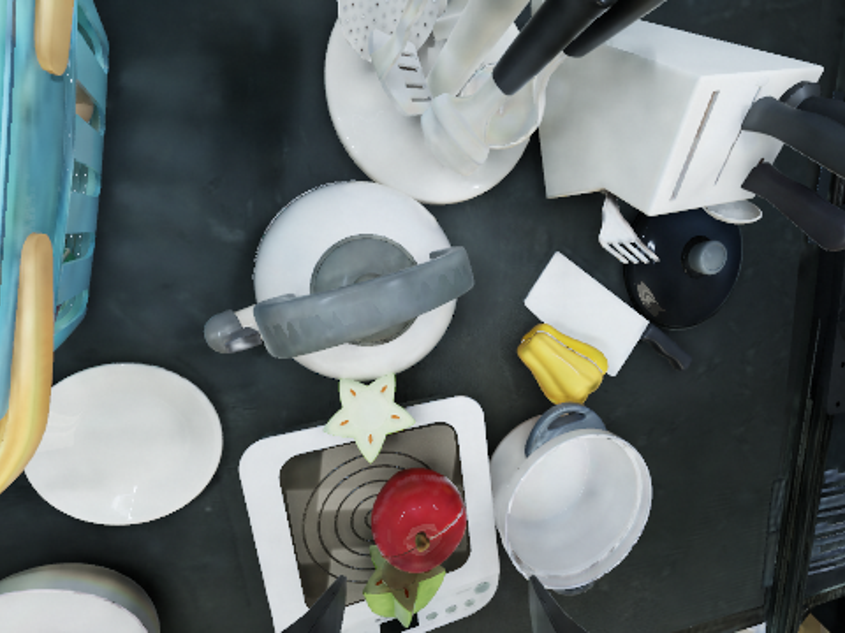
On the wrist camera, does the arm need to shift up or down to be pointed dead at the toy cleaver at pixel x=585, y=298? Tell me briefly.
Up, toward the toy cleaver.
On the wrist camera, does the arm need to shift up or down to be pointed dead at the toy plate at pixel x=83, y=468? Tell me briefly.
Up, toward the toy plate.
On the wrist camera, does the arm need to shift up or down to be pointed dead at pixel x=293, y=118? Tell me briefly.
Up, toward pixel x=293, y=118.
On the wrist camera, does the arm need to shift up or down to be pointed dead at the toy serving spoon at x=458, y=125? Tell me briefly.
Up, toward the toy serving spoon at x=458, y=125.
